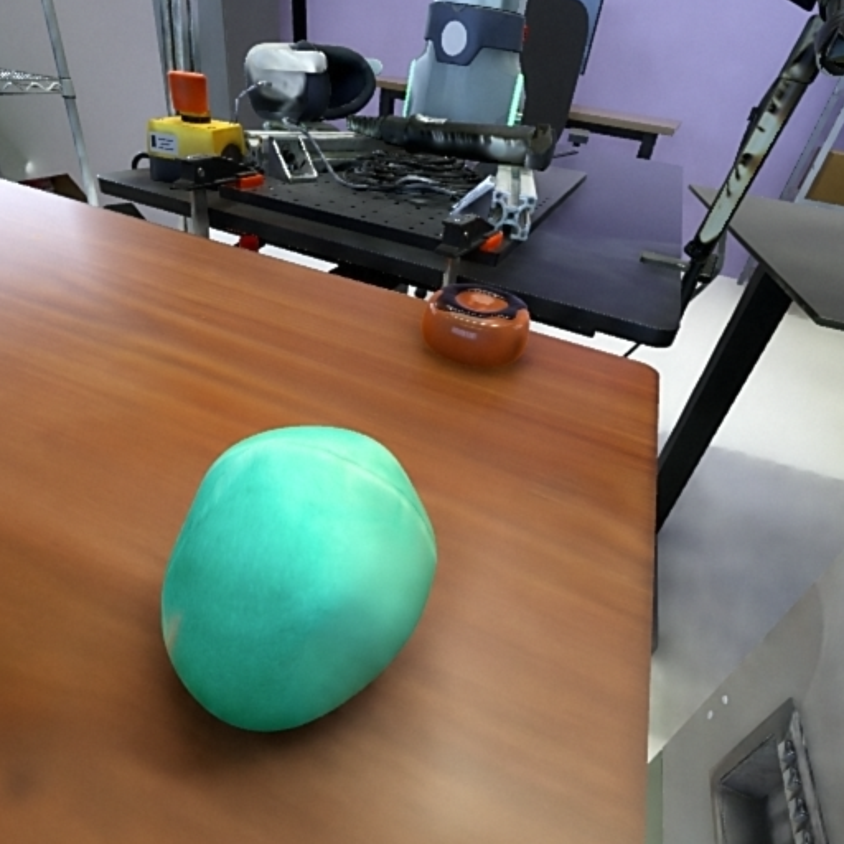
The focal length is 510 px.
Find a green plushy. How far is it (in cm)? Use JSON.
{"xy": [282, 628], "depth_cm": 9.5}
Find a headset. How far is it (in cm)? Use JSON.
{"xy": [342, 93], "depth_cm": 77.4}
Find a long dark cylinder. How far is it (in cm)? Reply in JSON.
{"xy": [482, 145], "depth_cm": 58.1}
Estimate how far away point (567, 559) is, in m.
0.175
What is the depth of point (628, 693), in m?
0.139
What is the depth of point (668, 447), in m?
1.098
